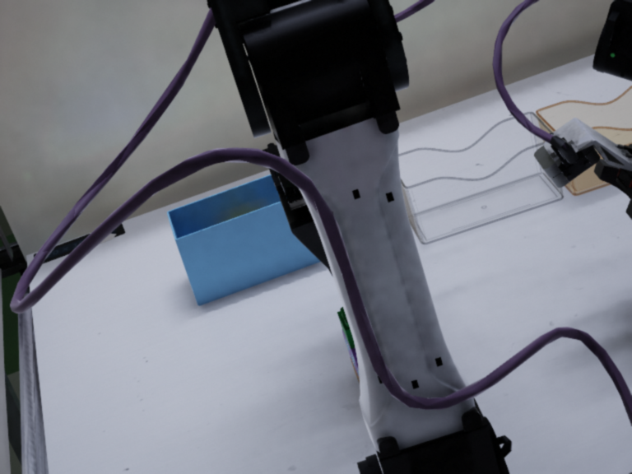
Pixel (288, 428) is at a depth of 104cm.
Pixel (624, 86) is at a depth of 143cm.
Pixel (476, 274) is at a depth of 116cm.
Pixel (321, 127) is at a depth of 67cm.
Pixel (280, 106) is at a depth of 64cm.
Pixel (370, 195) is at a depth of 67cm.
